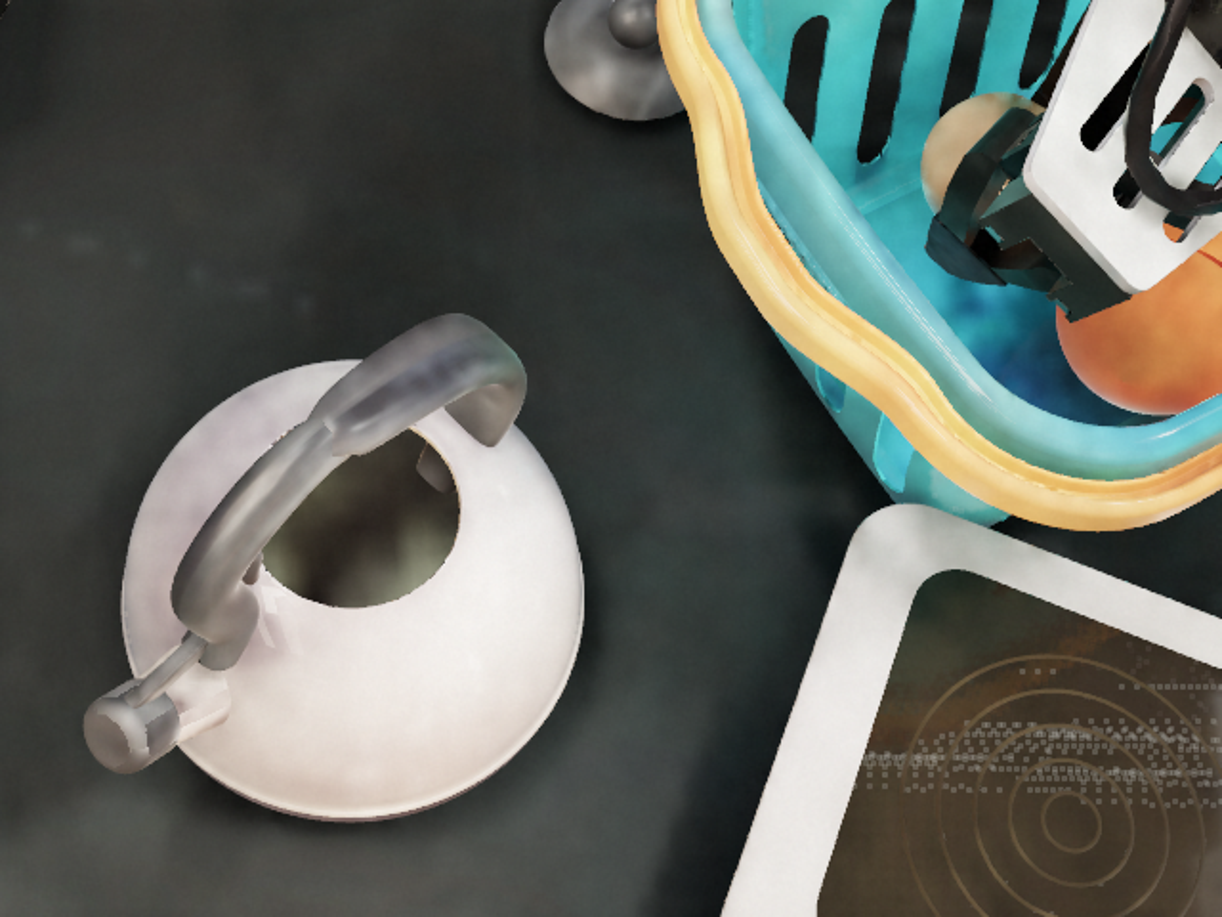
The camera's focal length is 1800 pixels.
| the kettle at (365, 501) est. width (cm) | 12 |
